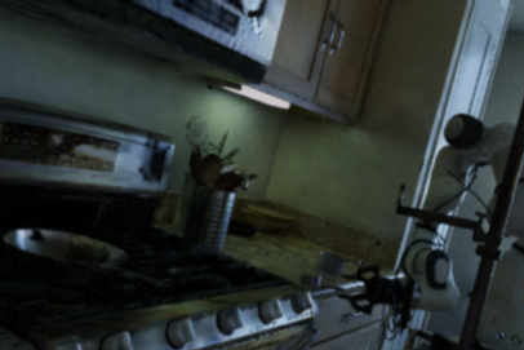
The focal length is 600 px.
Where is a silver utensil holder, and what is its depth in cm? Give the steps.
Position in the image: (227, 196)
Endpoints: (188, 211), (229, 221)
Size in the image = √((229 − 188)² + (221 − 211)²) = 42 px
Actual size ≈ 11.8 cm
Distance = focal length × actual size / size in the image = 600 × 11.8 / 42 = 168.6 cm
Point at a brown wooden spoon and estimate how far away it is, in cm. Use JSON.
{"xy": [214, 167], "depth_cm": 173.8}
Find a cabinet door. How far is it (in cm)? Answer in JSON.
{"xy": [363, 31], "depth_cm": 218.7}
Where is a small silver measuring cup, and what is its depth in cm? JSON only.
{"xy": [306, 277], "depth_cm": 161.1}
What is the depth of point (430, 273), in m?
1.698
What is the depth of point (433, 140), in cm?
221.8
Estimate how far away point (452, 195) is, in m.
1.748
